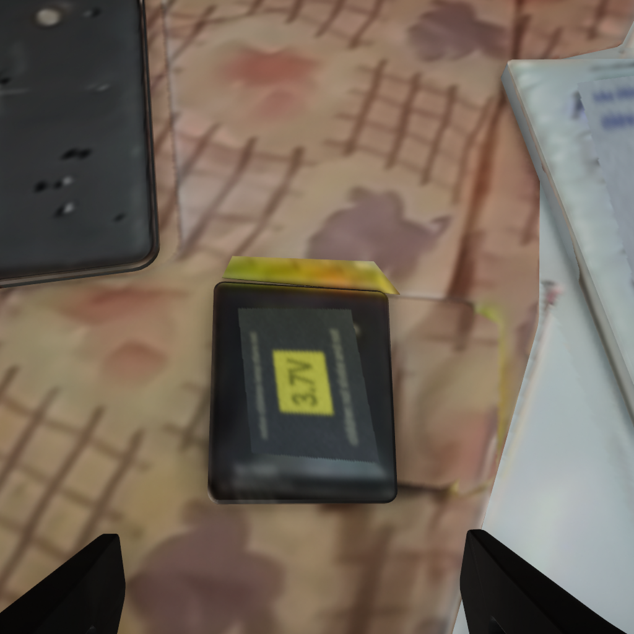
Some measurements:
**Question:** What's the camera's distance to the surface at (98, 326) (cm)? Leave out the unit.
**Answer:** 16.0

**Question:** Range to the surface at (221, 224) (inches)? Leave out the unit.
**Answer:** 6.9

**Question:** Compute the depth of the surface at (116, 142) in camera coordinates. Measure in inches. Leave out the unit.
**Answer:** 7.3

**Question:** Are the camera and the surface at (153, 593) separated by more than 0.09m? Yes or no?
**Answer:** Yes

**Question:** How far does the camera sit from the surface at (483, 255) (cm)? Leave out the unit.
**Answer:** 17.5

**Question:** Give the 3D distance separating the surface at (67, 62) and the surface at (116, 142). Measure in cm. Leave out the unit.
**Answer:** 4.1

